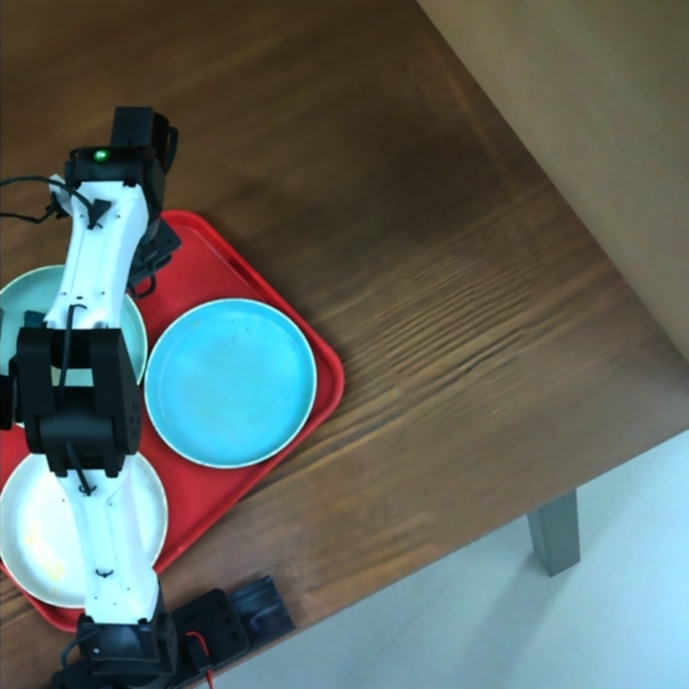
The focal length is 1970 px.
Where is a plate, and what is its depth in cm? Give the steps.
Pixel: (214, 391)
Opposite edges: (144, 383), (316, 383)
Span in pixels = 316 - 144 = 172 px
Real span: about 18.3 cm
Depth = focal length * real span / span in pixels = 1970 * 18.3 / 172 = 209.6 cm
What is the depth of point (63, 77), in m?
2.219
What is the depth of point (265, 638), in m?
2.001
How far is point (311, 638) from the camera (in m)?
2.761
